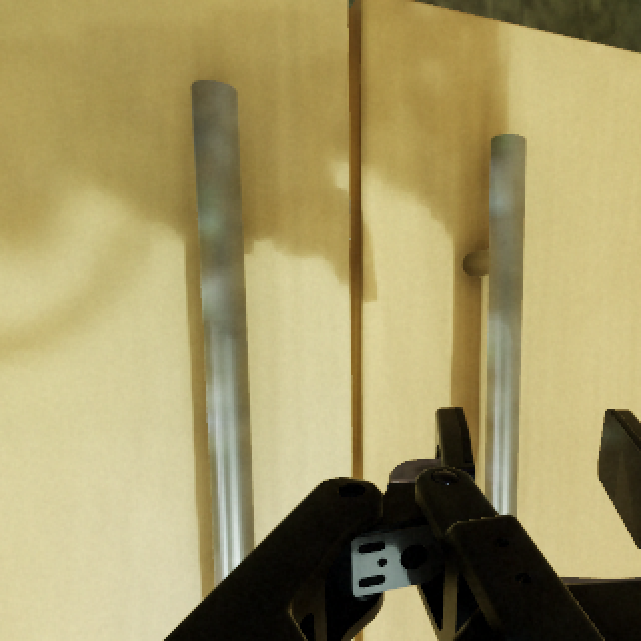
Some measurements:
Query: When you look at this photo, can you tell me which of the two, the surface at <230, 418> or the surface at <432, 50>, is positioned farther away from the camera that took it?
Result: the surface at <432, 50>
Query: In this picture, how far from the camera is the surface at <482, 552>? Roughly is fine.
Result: approximately 3 inches
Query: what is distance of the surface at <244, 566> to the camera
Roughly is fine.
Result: approximately 4 inches
